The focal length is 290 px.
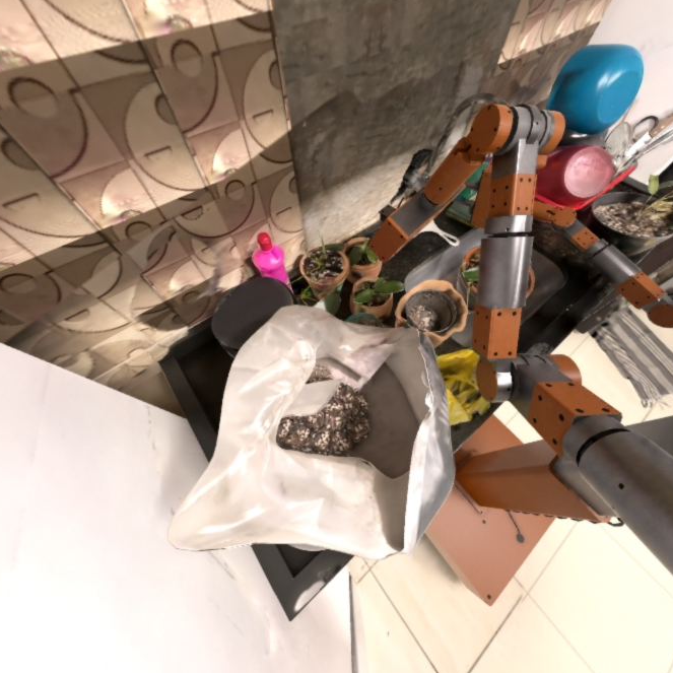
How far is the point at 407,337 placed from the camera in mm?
495

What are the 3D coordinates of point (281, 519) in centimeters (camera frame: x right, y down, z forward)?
(-6.0, 19.9, 32.6)

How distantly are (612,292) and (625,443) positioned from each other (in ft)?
5.892

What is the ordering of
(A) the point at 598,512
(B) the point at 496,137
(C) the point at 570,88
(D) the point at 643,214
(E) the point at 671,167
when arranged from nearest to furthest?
(B) the point at 496,137 < (A) the point at 598,512 < (C) the point at 570,88 < (D) the point at 643,214 < (E) the point at 671,167

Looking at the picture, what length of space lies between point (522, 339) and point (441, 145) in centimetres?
54.3

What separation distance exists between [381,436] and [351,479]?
12.3 centimetres

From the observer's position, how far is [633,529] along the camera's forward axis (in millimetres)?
227

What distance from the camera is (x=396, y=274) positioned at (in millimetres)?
835

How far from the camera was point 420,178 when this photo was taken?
805 millimetres

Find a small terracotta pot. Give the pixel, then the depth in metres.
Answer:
(367,298), 0.657 metres

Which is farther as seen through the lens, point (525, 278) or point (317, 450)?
point (317, 450)

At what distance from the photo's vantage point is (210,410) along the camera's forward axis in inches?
26.20

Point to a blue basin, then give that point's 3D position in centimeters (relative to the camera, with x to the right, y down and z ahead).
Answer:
[599, 70], at (67.5, -68.4, 68.2)

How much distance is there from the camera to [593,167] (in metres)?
0.745

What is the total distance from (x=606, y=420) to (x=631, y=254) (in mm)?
873

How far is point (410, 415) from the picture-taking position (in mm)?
502

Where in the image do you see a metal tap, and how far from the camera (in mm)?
[415, 183], 823 mm

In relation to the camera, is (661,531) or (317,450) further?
(317,450)

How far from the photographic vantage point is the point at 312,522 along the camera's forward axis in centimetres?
33.8

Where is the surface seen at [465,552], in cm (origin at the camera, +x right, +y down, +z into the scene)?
(48.9, 81.5, 112.2)
